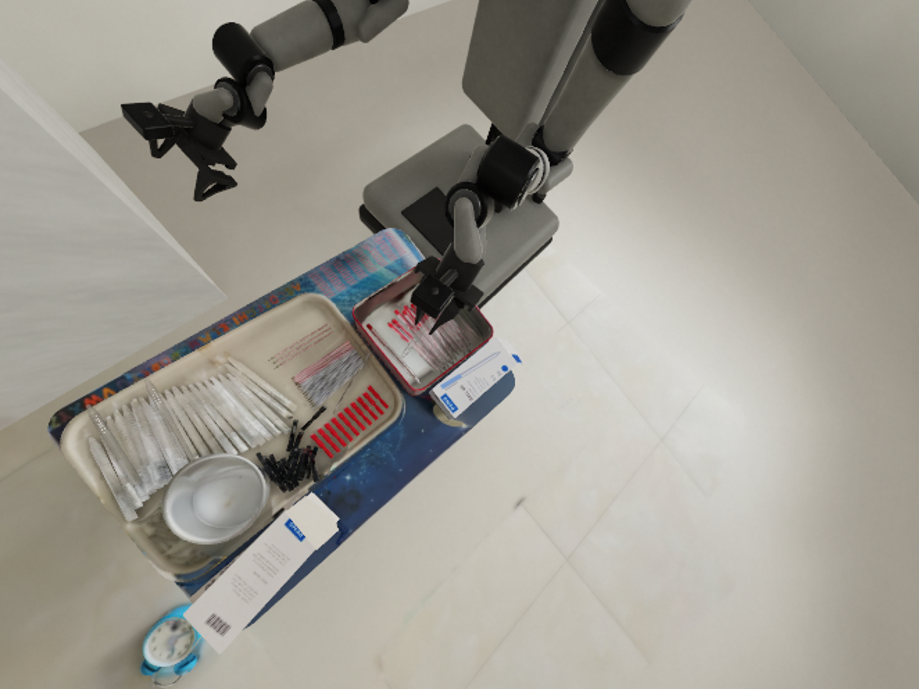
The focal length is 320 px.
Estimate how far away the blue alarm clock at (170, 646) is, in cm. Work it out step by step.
Real span ≈ 13.9 cm
Edges: (151, 625), (191, 670)
Span in the image = √((191 - 151)² + (670 - 625)²) = 60 px
Depth = focal length · real span / span in the image = 320 · 13.9 / 60 = 74.1 cm
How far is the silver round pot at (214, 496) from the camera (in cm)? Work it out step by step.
Real span ≈ 11.4 cm
Edges: (183, 466), (246, 529)
Span in the image = √((246 - 183)² + (529 - 466)²) = 89 px
Depth = focal length · real span / span in the image = 320 · 11.4 / 89 = 41.0 cm
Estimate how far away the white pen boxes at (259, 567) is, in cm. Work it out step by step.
Real span ≈ 6.2 cm
Edges: (244, 553), (280, 587)
Span in the image = √((280 - 244)² + (587 - 553)²) = 50 px
Depth = focal length · real span / span in the image = 320 · 6.2 / 50 = 39.7 cm
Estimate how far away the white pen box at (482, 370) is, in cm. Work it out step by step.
Real span ≈ 16.5 cm
Edges: (438, 406), (513, 347)
Span in the image = √((513 - 438)² + (406 - 347)²) = 95 px
Depth = focal length · real span / span in the image = 320 · 16.5 / 95 = 55.6 cm
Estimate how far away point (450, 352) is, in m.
0.56
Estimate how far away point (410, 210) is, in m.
0.91
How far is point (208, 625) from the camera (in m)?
0.37
